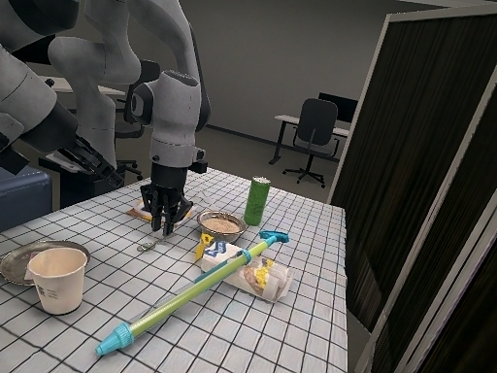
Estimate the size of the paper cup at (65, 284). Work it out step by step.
True size ≈ 10.3 cm
Edge pixels: (51, 248), (75, 309)
Size in pixels = √((75 − 51)² + (309 − 248)²) = 66 px
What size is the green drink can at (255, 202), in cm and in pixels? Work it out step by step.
True size ≈ 14.6 cm
Edge pixels: (250, 225), (262, 176)
Size in pixels = √((262 − 250)² + (225 − 176)²) = 50 px
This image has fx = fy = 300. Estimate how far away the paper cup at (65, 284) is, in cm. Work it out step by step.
Depth = focal length × true size / size in pixels = 300 × 10.3 / 66 = 46.8 cm
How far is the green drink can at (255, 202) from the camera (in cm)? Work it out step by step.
Depth = focal length × true size / size in pixels = 300 × 14.6 / 50 = 87.6 cm
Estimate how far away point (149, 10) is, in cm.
61.5
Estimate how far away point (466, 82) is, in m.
0.996
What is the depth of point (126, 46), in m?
0.883
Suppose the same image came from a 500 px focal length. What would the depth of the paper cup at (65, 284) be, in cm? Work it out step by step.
Depth = focal length × true size / size in pixels = 500 × 10.3 / 66 = 78.0 cm
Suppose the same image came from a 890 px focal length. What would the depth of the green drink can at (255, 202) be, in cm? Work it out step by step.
Depth = focal length × true size / size in pixels = 890 × 14.6 / 50 = 259.9 cm
